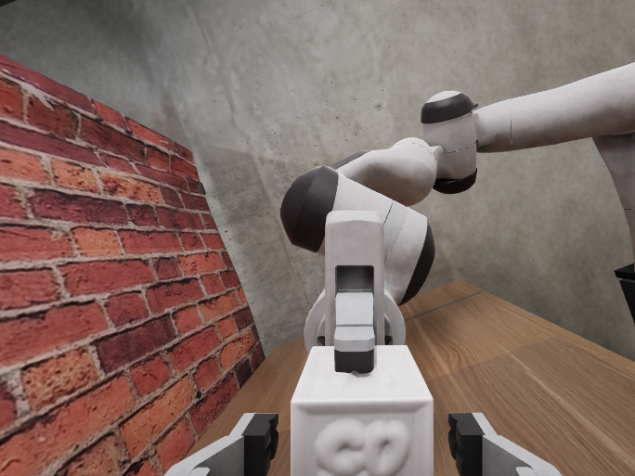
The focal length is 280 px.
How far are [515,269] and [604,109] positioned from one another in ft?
2.264

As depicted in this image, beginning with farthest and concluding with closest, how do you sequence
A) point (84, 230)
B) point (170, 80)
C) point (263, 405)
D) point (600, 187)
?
1. point (170, 80)
2. point (600, 187)
3. point (263, 405)
4. point (84, 230)

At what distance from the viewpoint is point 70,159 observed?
0.649 m

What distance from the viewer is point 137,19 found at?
46.93 inches

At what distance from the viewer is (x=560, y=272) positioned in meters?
0.898

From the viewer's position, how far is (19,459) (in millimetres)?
399

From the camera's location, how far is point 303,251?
3.564 ft

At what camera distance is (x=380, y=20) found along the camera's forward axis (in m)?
1.015

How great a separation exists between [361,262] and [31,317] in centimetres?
52.3

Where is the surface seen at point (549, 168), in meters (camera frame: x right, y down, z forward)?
(0.880, -0.263, 0.900)

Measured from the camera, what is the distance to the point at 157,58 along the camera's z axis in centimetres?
118.1

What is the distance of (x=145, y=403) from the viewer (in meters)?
0.565

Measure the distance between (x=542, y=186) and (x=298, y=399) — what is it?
120.5cm

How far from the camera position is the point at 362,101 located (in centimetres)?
103.3

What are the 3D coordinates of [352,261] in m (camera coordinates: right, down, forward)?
(0.024, 0.014, 0.164)

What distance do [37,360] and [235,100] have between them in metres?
0.961

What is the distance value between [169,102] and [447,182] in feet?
3.569

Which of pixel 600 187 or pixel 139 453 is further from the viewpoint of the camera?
pixel 600 187

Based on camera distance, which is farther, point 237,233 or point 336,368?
point 237,233

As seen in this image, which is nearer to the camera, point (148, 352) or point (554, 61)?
point (148, 352)

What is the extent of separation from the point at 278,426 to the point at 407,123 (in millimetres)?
995

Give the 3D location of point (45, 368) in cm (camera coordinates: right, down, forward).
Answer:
(-35.5, 17.9, 45.9)

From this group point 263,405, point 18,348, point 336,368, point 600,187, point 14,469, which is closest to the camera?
point 336,368
